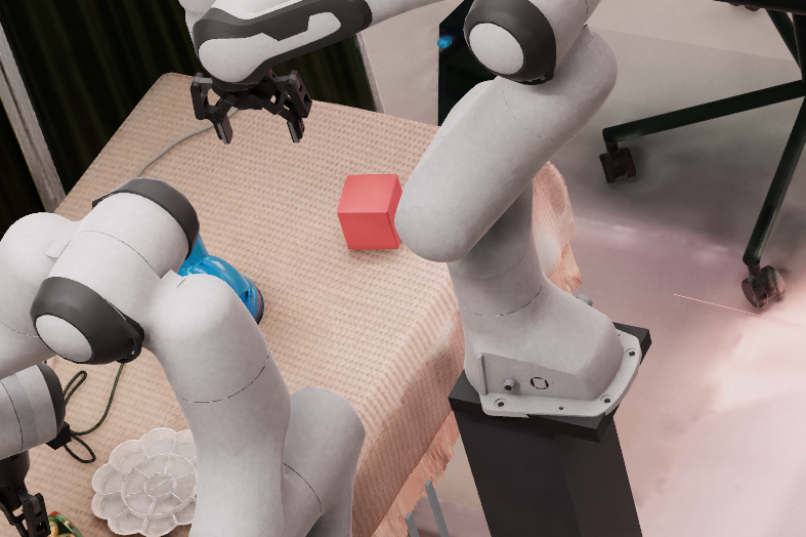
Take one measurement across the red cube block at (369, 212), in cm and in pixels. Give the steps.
Actual span ≈ 10.0 cm
Endpoints: (369, 174), (369, 249)
Span in pixels = 249 − 174 = 75 px
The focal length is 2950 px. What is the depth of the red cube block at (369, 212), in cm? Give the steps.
Distance = focal length × actual span ÷ span in pixels = 2950 × 10.0 ÷ 75 = 393.3 cm
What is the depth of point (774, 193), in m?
4.717
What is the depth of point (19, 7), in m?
4.301
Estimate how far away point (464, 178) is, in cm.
337.0
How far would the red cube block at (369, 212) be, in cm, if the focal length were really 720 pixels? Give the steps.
Distance = focal length × actual span ÷ span in pixels = 720 × 10.0 ÷ 75 = 96.0 cm
